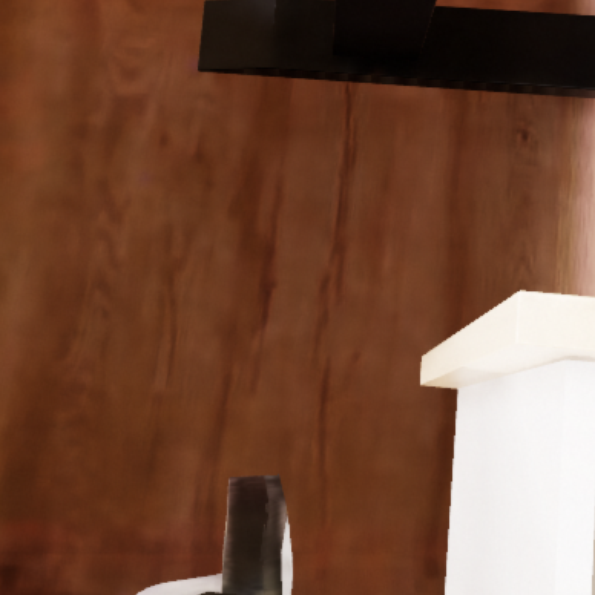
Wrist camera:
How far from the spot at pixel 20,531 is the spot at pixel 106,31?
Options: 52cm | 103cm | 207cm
52cm
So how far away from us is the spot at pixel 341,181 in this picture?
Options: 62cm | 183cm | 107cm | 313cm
107cm
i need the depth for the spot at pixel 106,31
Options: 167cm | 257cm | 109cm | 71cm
109cm
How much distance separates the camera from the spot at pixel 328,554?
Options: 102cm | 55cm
102cm
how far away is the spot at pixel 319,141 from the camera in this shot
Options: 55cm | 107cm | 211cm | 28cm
107cm
